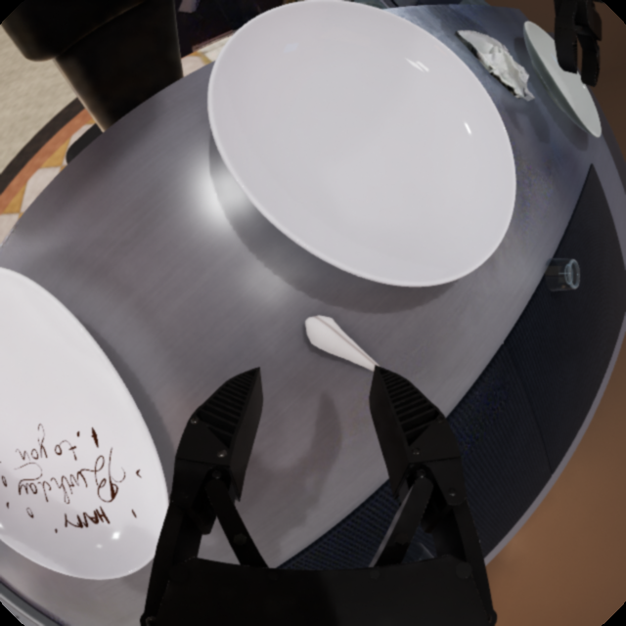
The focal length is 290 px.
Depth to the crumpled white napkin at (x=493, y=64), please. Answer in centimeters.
Roughly 28.1 cm from the viewpoint.
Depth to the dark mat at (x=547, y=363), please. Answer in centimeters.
Roughly 35.2 cm from the viewpoint.
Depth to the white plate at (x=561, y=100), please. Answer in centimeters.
Roughly 31.5 cm from the viewpoint.
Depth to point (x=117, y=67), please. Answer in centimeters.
Roughly 24.0 cm from the viewpoint.
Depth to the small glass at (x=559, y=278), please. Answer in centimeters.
Roughly 31.2 cm from the viewpoint.
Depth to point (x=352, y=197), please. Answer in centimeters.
Roughly 23.6 cm from the viewpoint.
